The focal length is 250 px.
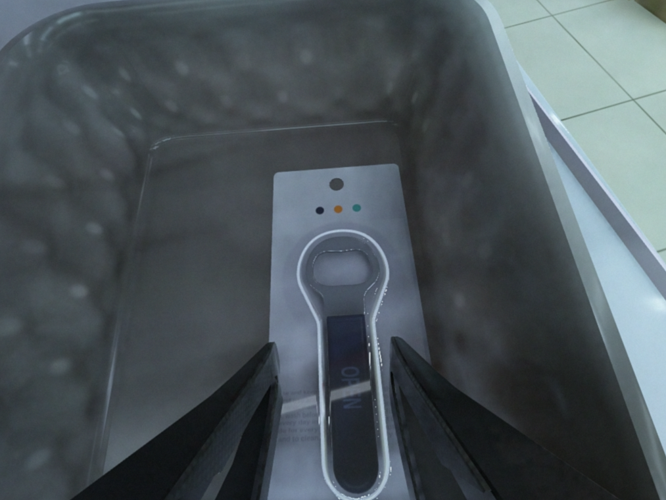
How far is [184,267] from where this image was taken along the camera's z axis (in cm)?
13.1

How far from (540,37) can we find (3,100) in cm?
187.4

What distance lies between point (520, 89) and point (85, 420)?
0.206 meters

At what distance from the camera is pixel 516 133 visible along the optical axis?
0.264 ft

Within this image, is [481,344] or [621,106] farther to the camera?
[621,106]

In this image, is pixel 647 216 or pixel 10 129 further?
pixel 647 216

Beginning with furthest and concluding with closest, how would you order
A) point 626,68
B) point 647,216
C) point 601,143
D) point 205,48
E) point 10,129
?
1. point 626,68
2. point 601,143
3. point 647,216
4. point 205,48
5. point 10,129

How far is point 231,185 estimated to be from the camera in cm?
14.6

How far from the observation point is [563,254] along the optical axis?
66 mm

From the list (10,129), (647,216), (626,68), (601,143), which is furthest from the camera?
(626,68)

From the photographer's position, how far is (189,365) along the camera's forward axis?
115 millimetres

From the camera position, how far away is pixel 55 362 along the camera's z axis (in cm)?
9.7

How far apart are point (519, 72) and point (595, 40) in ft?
6.161

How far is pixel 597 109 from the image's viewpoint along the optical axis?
106.7 cm

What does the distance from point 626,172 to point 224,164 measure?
145.9cm

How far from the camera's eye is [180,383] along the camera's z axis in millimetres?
113

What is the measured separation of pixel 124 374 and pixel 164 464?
9.9cm

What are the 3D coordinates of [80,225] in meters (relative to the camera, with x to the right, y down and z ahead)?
(-0.114, -0.011, 0.113)

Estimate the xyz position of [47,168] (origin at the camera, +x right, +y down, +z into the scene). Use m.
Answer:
(-0.121, -0.035, 0.106)

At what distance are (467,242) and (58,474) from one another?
17.7 centimetres

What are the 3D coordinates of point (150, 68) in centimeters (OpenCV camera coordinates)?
(-9.4, -9.3, 12.8)

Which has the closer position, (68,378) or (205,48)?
(68,378)

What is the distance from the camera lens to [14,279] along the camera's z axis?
3.64 inches
